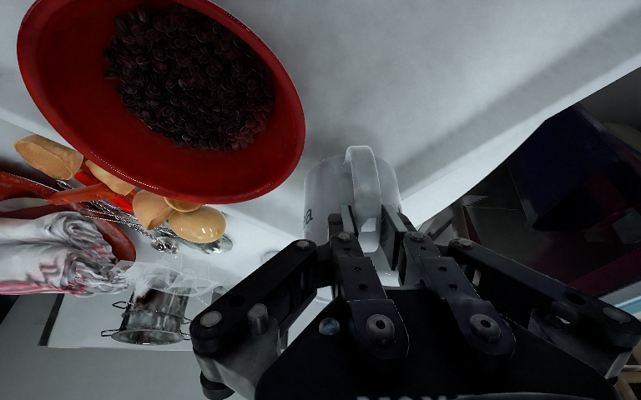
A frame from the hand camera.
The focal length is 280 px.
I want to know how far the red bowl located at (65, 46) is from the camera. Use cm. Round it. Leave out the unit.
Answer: 16
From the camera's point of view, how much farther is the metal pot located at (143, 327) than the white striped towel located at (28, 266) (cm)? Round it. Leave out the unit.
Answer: 13
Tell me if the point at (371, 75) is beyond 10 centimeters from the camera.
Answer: yes
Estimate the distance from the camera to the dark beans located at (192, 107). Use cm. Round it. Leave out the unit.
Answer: 22
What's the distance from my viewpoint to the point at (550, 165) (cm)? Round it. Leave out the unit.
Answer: 98
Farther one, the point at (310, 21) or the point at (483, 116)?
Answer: point at (483, 116)
